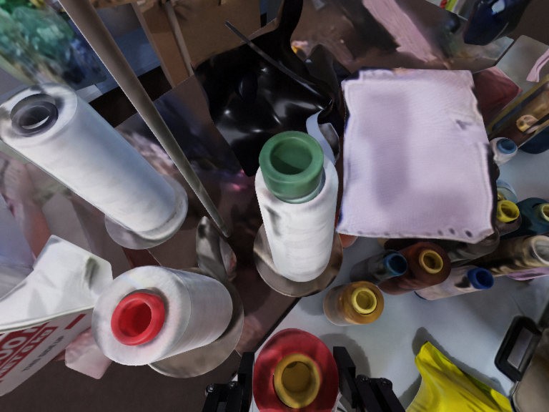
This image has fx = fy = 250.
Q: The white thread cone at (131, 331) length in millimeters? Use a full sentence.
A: Taking its longest dimension, the white thread cone at (131, 331) measures about 104 mm.
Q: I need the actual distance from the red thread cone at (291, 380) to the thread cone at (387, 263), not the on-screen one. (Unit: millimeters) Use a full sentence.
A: From the red thread cone at (291, 380) to the thread cone at (387, 263) it is 146 mm.
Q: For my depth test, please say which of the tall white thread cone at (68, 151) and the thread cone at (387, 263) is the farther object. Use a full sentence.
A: Out of the tall white thread cone at (68, 151) and the thread cone at (387, 263), the one further from the camera is the thread cone.
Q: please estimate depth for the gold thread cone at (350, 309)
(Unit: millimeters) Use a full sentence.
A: The z-distance from the camera to the gold thread cone at (350, 309) is 247 mm.
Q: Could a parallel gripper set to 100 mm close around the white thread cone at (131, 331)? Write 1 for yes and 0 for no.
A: 1
